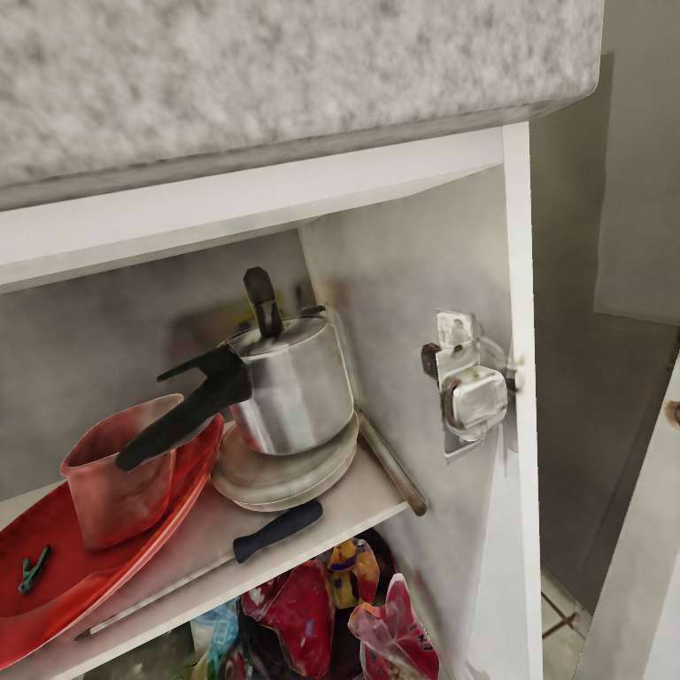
* **the red crumpled bag at pixel (302,637) observed depth:** 0.485 meters.
* **farther one between the dark handled screwdriver at pixel (251,544) and the surface at (353,677):** The surface at (353,677).
* **depth to the green clothes peg at pixel (33,574):** 0.357 meters.
